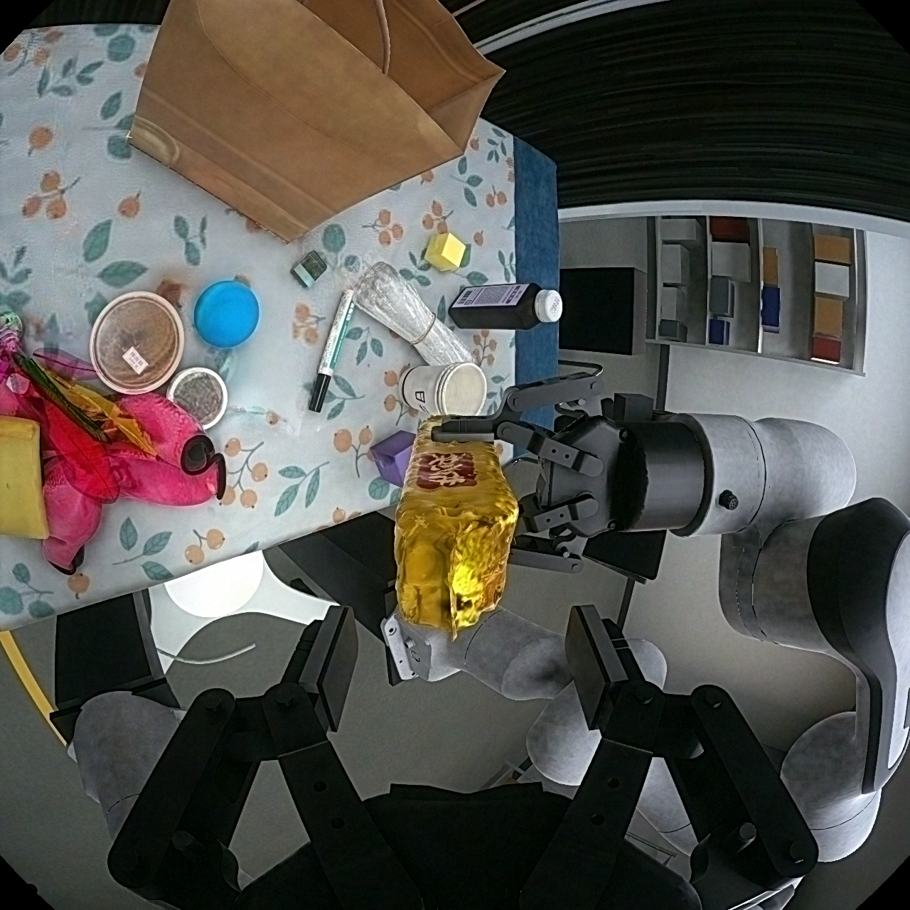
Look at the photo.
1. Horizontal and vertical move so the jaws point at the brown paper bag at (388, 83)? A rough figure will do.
left 4 cm / up 24 cm
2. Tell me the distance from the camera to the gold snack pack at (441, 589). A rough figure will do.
around 15 cm
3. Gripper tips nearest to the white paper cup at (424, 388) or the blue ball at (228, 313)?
the blue ball
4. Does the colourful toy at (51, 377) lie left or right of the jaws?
left
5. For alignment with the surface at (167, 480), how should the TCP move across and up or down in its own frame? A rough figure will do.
left 26 cm / down 2 cm
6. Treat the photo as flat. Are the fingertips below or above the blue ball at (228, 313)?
below
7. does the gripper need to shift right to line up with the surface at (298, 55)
no
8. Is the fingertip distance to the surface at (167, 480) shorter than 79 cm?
yes
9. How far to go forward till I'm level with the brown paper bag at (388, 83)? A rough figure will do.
around 11 cm
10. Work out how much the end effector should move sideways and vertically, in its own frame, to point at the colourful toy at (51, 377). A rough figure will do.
left 32 cm / up 9 cm
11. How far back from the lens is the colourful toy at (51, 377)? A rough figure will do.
around 22 cm
